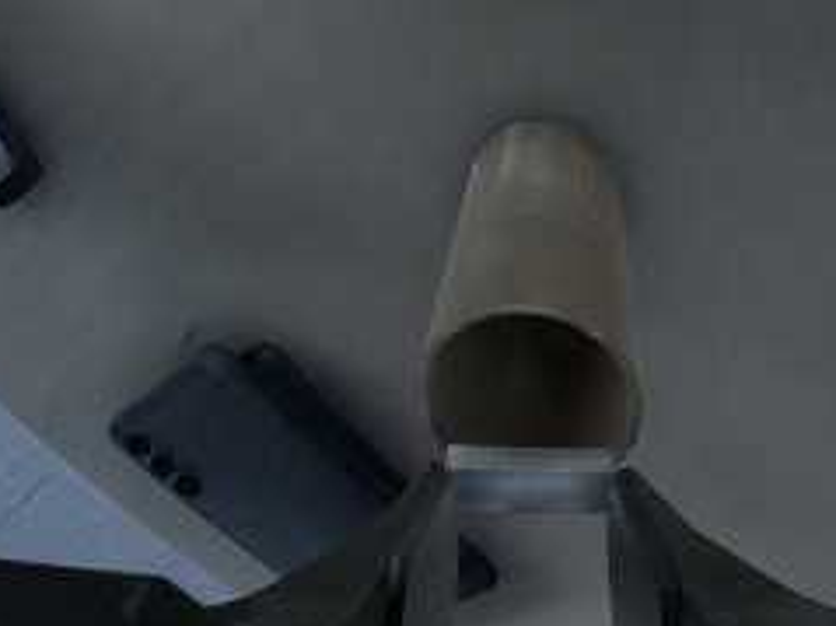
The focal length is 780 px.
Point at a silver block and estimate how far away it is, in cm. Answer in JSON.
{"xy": [568, 480], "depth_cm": 13.9}
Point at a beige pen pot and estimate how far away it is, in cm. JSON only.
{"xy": [568, 337], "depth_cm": 22.2}
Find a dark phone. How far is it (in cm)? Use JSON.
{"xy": [313, 396], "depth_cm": 29.1}
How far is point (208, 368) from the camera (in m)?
0.269
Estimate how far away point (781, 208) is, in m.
0.244
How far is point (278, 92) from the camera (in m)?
0.229
